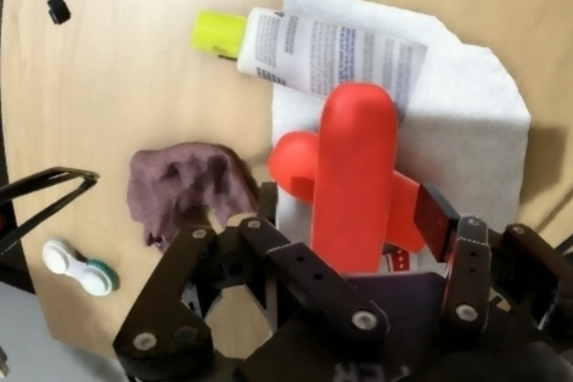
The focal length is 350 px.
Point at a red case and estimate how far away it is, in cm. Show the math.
Position in the image: (368, 169)
Endpoints: (315, 175), (392, 181)
Apparent size = sqrt((392 - 315)^2 + (181 - 175)^2) = 77 px
Physical size ≈ 4.0 cm
Depth = focal length * physical size / apparent size = 350 * 4.0 / 77 = 18.2 cm
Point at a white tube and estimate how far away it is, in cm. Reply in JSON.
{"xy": [268, 48], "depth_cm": 15.1}
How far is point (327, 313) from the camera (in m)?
0.075
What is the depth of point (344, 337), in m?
0.070
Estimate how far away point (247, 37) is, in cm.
14.7
